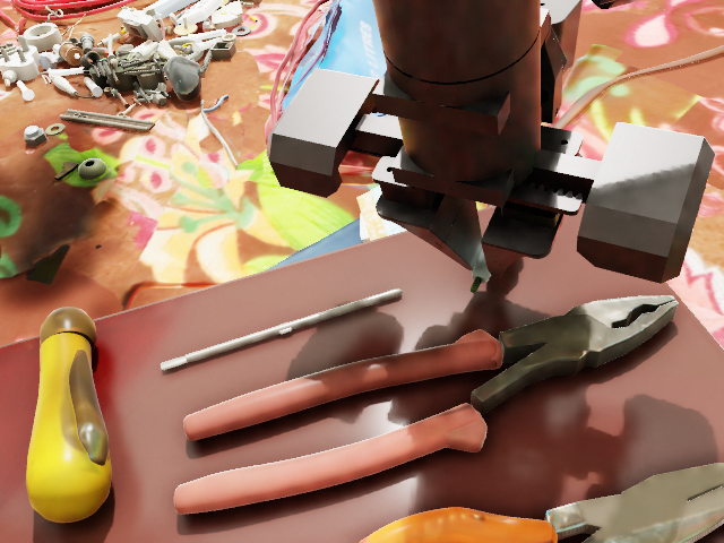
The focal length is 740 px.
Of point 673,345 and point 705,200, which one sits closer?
point 673,345

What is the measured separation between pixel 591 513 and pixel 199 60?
0.661m

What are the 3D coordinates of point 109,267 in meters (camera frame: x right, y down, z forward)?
(-0.200, -0.003, 0.586)

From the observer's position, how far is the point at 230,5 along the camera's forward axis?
854mm

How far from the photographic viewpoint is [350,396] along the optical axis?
1.191 feet

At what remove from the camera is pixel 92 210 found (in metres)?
0.639

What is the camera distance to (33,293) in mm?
574

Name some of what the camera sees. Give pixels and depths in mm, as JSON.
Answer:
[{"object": "thin metal rod", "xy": [324, 316], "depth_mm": 396}, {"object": "salmon-red handled pliers", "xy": [574, 335], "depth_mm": 357}, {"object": "brown strap", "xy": [572, 111], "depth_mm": 661}, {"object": "yellow handled screwdriver", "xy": [65, 358], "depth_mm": 366}]

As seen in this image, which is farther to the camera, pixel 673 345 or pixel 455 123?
pixel 673 345

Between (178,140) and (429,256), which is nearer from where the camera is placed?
(429,256)

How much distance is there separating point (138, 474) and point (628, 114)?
516mm

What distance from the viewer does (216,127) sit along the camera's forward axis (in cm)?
71.0

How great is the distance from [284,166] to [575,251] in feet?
0.581

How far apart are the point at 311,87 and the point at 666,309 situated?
0.203 metres

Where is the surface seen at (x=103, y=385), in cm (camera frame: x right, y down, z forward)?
(-13.4, 5.9, 38.4)

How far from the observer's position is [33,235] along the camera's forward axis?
2.048ft

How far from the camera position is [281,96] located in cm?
69.5

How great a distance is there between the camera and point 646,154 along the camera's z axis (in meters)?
0.288
